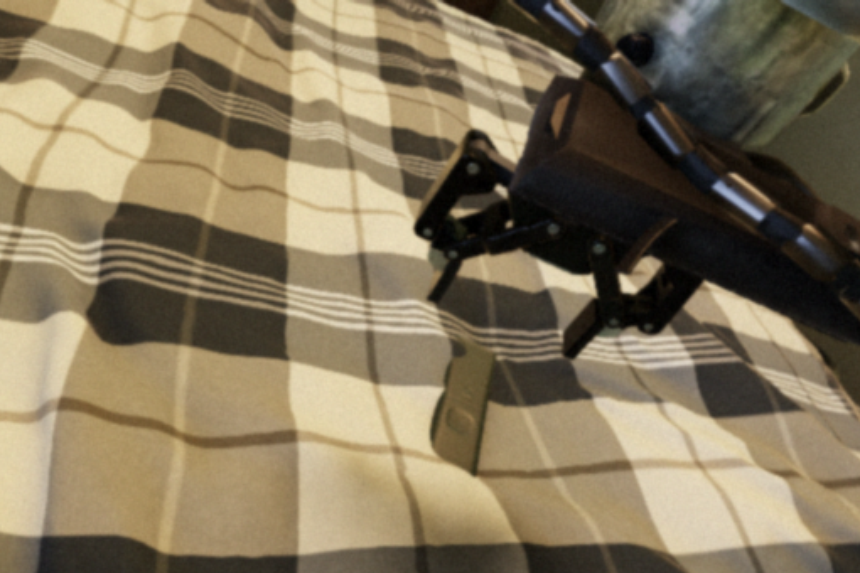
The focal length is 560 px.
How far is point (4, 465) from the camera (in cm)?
32.2
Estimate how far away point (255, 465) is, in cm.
37.4
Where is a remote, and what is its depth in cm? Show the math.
Pixel: (471, 391)
Edge pixels: (436, 401), (487, 409)
Span in the image = sqrt((487 - 436)^2 + (409 - 401)^2) = 52 px
Actual span ≈ 4.8 cm
Depth = focal length * actual span / span in the image = 560 * 4.8 / 52 = 51.7 cm
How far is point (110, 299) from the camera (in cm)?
43.1
